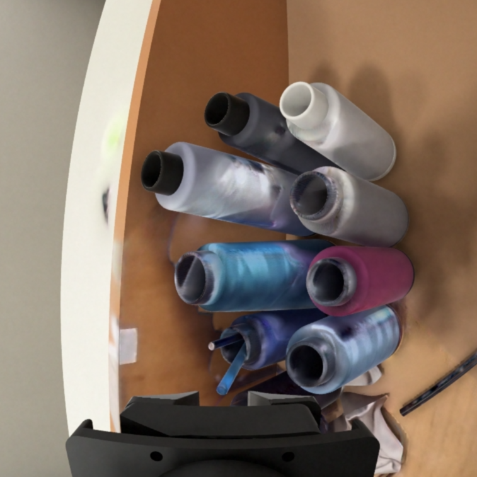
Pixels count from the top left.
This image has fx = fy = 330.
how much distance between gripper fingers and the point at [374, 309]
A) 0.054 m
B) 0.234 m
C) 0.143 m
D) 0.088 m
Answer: C
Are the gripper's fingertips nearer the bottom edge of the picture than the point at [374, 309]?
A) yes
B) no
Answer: A
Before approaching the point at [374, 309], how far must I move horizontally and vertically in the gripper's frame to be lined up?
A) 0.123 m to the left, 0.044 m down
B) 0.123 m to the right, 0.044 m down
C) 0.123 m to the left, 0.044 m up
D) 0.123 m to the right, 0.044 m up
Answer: D
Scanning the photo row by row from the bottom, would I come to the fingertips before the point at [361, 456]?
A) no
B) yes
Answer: A
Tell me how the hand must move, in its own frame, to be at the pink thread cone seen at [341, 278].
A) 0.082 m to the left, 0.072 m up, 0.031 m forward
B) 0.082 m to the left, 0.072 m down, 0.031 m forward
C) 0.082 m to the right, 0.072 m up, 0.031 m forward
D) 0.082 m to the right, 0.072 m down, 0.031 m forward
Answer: C
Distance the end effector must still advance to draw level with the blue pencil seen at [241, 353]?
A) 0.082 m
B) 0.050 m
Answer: B
